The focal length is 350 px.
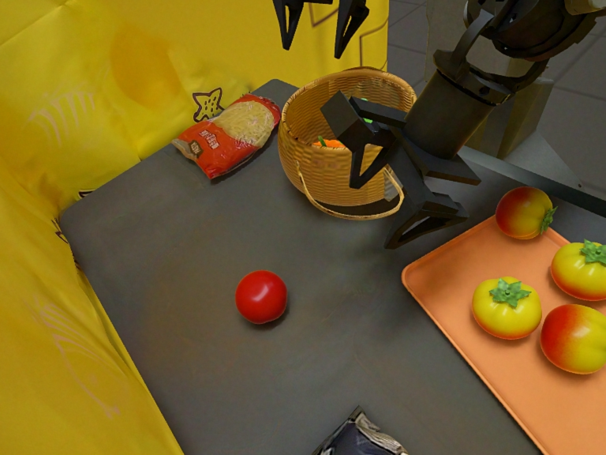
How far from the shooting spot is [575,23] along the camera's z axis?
0.780 feet

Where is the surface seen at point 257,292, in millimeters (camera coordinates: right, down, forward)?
(-59, 84, 455)

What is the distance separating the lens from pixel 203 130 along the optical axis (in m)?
0.74

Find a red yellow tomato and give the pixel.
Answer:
(518, 211)

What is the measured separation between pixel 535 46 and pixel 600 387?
35.9 cm

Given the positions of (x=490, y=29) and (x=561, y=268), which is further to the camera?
(x=561, y=268)

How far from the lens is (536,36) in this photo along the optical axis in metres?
0.24

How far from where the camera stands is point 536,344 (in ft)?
1.35

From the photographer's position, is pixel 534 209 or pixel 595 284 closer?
pixel 595 284

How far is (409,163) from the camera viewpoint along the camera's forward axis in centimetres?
30.1

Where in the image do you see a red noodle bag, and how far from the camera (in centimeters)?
(231,149), 69.6 centimeters

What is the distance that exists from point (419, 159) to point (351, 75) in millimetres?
371

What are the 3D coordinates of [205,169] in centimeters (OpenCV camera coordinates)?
(-19.1, -11.4, 69.1)

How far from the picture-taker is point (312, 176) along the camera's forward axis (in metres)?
0.52

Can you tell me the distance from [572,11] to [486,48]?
1.411 feet

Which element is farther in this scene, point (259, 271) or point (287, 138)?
point (287, 138)

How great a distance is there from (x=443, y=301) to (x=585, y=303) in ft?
0.54

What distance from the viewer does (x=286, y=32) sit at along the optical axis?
1.754 feet

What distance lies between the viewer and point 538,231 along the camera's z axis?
47.2 centimetres
